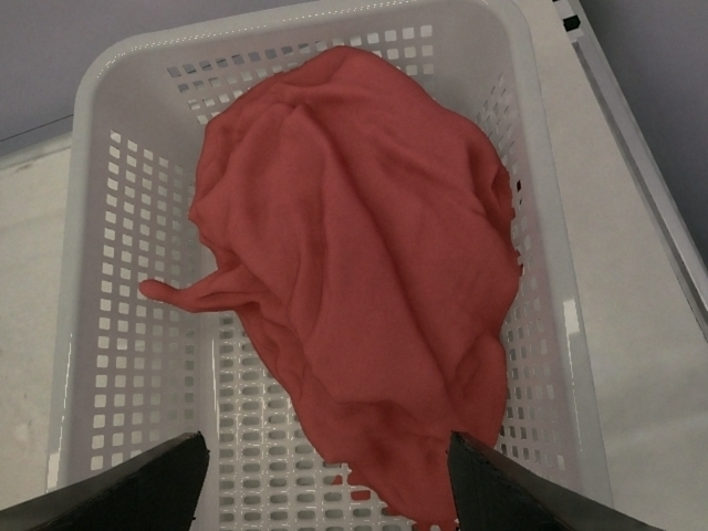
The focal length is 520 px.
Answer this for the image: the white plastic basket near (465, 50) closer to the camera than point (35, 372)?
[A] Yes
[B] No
A
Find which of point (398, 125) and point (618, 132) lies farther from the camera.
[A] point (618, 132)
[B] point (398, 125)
A
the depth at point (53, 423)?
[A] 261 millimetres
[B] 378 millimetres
A
